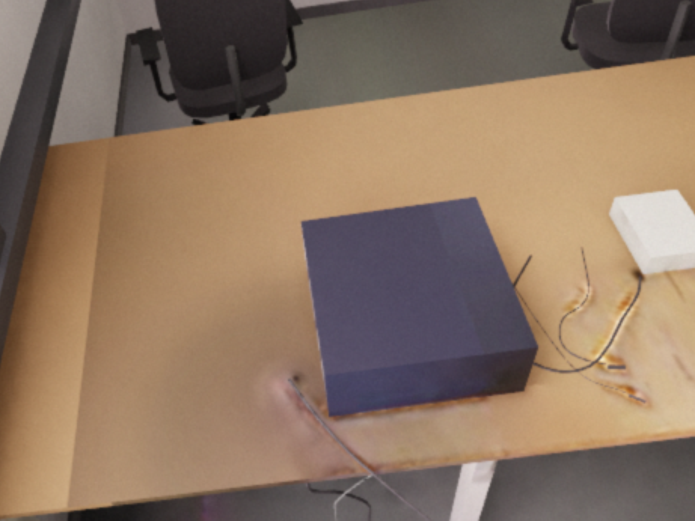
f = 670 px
The dark blue box at x=385, y=291 has a width of 0.41 m.
The white box at x=664, y=229 is approximately 0.17 m in width.
